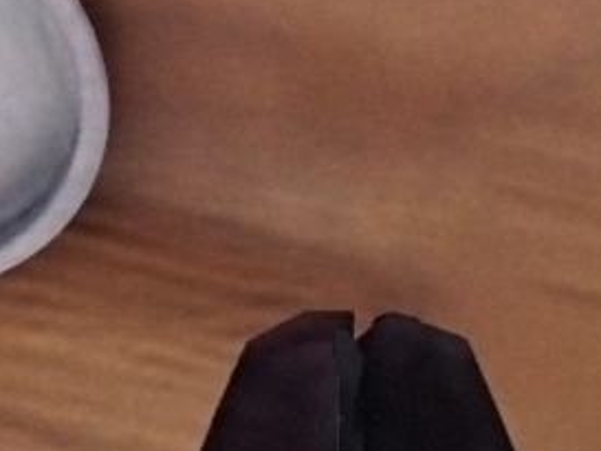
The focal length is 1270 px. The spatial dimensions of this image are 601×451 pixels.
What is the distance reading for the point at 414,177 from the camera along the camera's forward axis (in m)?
0.178

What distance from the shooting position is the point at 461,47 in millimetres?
166

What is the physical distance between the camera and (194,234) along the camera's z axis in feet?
0.607

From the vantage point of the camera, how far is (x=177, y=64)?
6.67 inches

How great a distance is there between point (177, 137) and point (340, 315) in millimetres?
61

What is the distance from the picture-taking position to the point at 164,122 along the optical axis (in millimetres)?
174

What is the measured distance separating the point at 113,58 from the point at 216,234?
3.1 centimetres

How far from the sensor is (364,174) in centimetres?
17.8

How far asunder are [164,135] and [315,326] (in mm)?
61

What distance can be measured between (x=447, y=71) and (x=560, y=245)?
1.32 inches

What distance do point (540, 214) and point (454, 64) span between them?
0.028m

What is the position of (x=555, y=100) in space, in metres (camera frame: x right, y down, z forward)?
(0.034, -0.017, 0.170)

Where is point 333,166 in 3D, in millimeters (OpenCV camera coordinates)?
(5, -8, 178)

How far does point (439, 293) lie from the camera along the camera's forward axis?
190mm

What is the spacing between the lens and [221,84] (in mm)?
171

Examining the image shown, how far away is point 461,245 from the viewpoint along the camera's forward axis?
18.5 centimetres

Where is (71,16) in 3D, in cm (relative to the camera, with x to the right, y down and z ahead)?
(-2.8, -2.6, 15.6)
